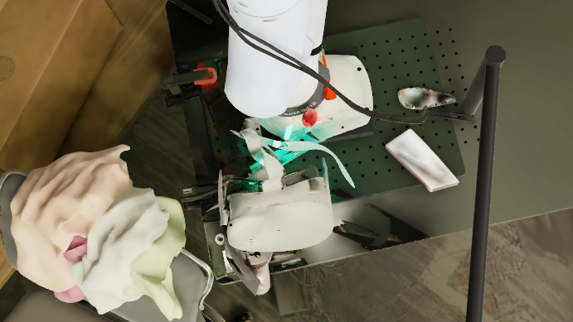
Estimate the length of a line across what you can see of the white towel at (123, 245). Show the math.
Real size ≈ 24.5 cm
Edge pixels: (94, 306), (151, 188)
Size in pixels = √((151 − 94)² + (306 − 188)²) = 131 px
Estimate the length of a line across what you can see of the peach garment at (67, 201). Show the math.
Real size ≈ 27.2 cm
Edge pixels: (24, 276), (96, 151)
Size in pixels = √((96 − 24)² + (276 − 151)²) = 144 px
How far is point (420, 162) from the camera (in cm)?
153.6
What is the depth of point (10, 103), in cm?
162.5
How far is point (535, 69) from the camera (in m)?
1.638
